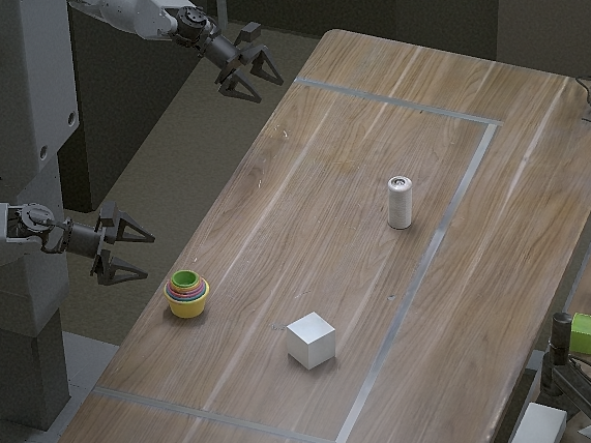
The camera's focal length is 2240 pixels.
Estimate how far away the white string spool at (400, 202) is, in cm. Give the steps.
Physical size ≈ 11.3 cm
Endpoints: (400, 175), (400, 229)
Size in the image = 229 - 175 = 54 px
Distance from the camera = focal length · physical size / size in the image = 2240 · 11.3 / 54 = 468.7 cm
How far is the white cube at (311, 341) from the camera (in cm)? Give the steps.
Physical size ≈ 9.3 cm
Endpoints: (299, 318), (323, 362)
Size in the image = √((323 - 299)² + (362 - 318)²) = 50 px
Distance from the camera = focal length · physical size / size in the image = 2240 · 9.3 / 50 = 416.6 cm
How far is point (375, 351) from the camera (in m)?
4.241
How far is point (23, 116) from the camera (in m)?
4.346
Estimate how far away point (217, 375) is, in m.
4.187
